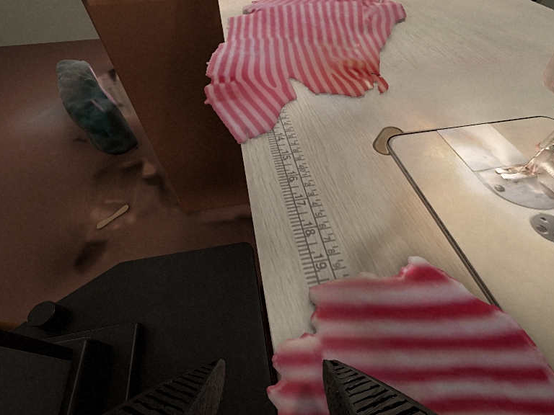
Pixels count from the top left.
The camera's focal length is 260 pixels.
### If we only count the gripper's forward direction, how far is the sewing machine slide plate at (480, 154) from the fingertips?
11.9 centimeters from the fingertips.

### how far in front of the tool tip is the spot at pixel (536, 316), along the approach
That'd be 3.3 centimeters.

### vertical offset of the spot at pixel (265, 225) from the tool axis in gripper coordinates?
Move 5.2 centimeters up.

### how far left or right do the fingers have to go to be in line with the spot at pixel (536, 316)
Roughly 14.5 centimeters right.

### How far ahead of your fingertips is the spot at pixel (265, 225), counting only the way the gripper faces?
Approx. 7.3 centimeters.

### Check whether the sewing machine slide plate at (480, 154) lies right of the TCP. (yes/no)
yes

